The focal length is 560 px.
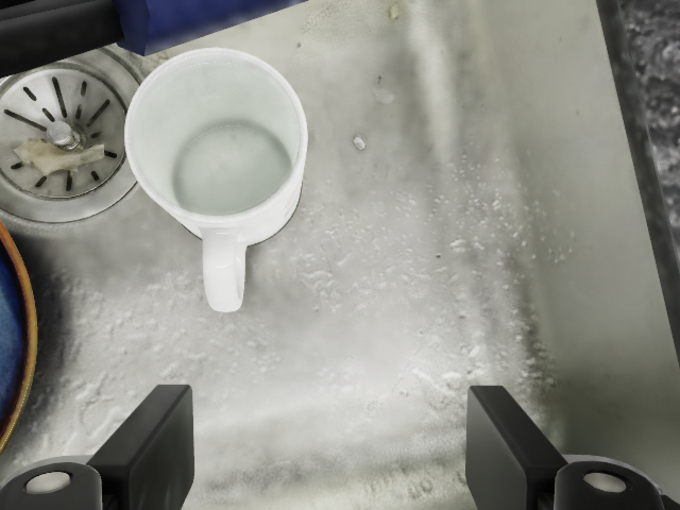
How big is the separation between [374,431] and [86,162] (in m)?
0.247

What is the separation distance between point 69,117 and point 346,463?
0.913ft

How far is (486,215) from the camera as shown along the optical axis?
346 millimetres

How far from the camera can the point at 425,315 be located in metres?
0.346

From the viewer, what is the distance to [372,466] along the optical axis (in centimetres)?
33.0

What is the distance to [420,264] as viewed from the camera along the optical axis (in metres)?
0.348

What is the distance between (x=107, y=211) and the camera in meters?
0.333

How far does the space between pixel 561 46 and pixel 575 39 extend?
11 millimetres

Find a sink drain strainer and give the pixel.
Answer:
(46, 131)

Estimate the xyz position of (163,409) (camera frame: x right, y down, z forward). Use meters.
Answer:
(-0.031, 0.028, 0.098)

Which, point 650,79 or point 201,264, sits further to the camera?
point 201,264

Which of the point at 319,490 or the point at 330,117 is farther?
the point at 330,117

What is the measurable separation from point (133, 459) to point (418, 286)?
0.278 m

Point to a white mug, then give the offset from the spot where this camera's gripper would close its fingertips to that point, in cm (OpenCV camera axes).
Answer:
[215, 175], offset (-5.4, -7.2, 12.9)

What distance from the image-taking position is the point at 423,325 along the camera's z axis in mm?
345

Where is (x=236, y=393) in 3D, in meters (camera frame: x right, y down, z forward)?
(-0.061, 0.082, 0.327)

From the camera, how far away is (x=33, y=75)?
34.0 centimetres

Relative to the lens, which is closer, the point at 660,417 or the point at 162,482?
the point at 162,482

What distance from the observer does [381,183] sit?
351 mm
